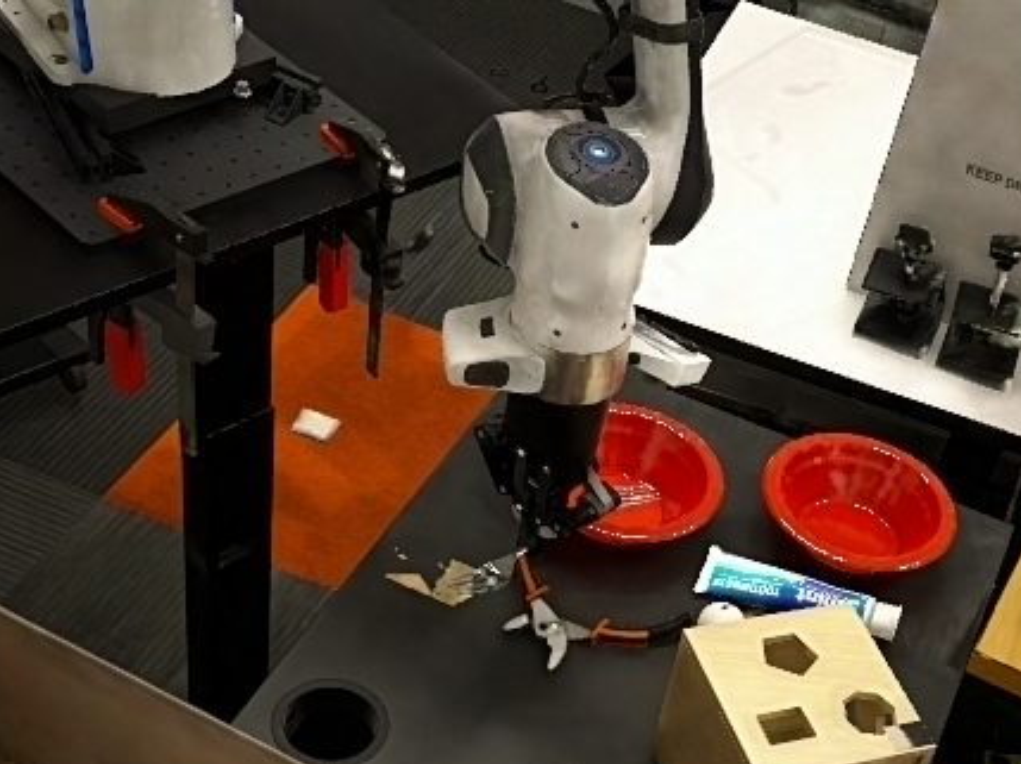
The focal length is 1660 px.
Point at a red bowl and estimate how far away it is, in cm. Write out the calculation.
Location: (819, 493)
Edge pixels: (768, 460), (947, 549)
Size in the image = √((947 - 768)² + (549 - 460)²) = 200 px
True size ≈ 17.8 cm
Distance = focal length × true size / size in the image = 1660 × 17.8 / 200 = 147.7 cm
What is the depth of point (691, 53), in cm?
113.8
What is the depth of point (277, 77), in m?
1.455
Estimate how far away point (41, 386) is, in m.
2.518
